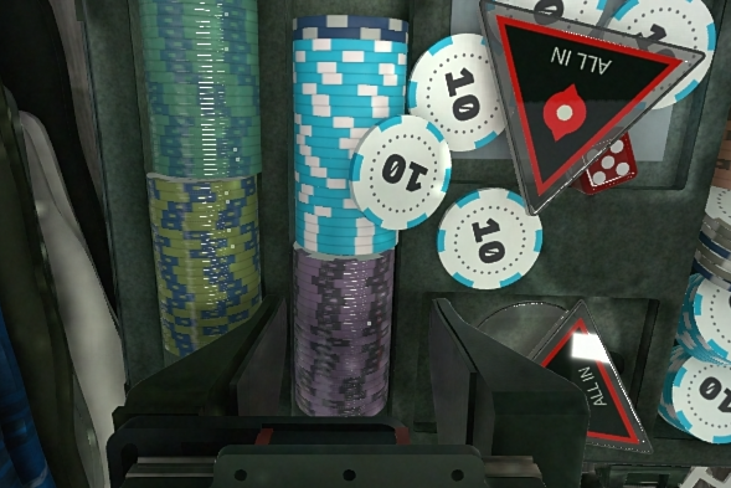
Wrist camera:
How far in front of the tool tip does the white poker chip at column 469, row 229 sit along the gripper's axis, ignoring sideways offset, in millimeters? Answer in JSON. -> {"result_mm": 8}
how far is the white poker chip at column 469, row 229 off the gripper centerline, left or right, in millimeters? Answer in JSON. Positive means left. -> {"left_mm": -43}
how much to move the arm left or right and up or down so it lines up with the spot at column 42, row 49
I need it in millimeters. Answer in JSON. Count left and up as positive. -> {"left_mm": 127, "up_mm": 107}
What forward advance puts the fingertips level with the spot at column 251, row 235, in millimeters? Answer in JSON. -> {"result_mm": 8}
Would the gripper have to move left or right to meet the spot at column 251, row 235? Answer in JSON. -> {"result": "left"}
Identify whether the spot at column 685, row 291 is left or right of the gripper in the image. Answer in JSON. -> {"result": "right"}
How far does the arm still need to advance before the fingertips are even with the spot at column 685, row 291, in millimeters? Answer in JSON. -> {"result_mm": 13}
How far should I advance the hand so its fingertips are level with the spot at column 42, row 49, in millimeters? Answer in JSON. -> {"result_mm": 42}
